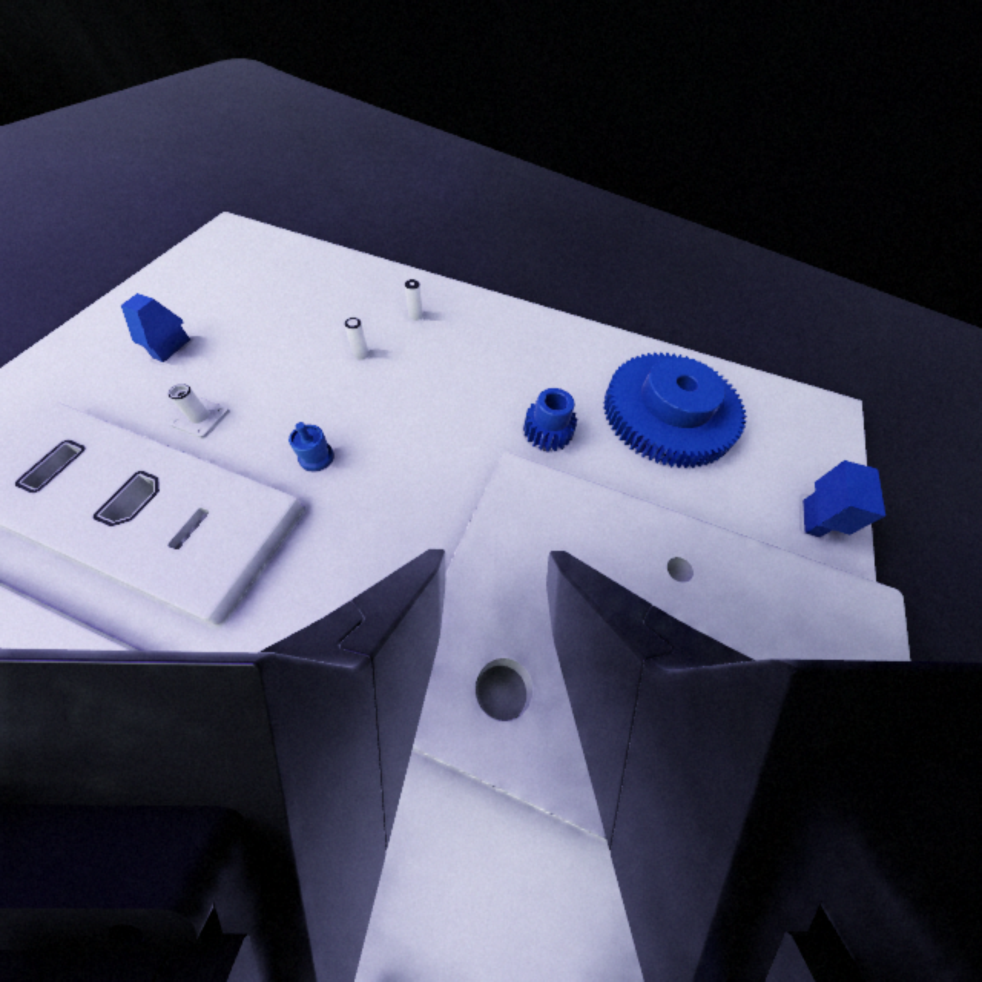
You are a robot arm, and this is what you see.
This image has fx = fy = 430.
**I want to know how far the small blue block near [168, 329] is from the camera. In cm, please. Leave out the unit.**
19.8

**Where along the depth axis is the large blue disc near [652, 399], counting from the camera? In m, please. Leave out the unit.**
0.185

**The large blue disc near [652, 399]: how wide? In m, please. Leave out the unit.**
0.061

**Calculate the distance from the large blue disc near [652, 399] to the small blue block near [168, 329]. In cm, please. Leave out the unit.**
22.3

